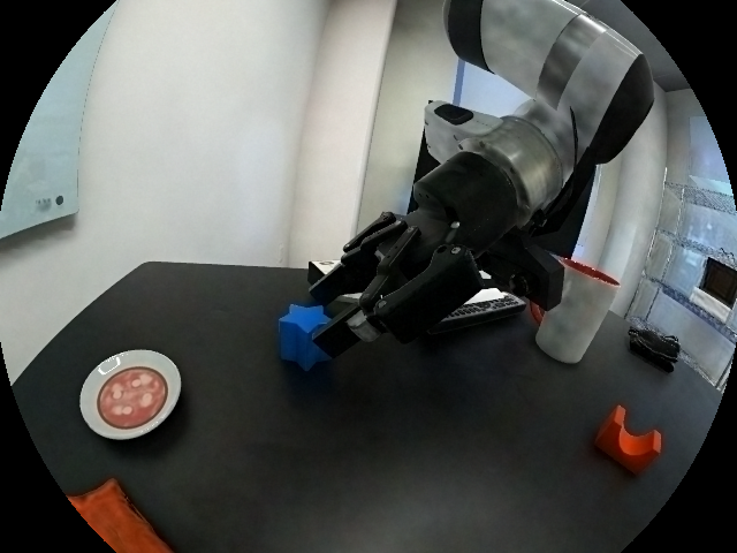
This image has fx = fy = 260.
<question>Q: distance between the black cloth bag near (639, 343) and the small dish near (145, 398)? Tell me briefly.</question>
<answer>About 0.630 meters.</answer>
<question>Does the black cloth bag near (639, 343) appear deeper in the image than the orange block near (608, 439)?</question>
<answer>yes</answer>
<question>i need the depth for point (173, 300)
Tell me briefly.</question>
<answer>I'd say 0.247 meters.</answer>
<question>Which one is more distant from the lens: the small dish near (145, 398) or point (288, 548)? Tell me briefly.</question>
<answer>Farther: the small dish near (145, 398)</answer>
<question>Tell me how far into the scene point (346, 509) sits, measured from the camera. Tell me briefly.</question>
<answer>About 0.095 meters from the camera.</answer>
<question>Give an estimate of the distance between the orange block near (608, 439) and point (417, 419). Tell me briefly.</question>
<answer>roughly 0.170 meters</answer>
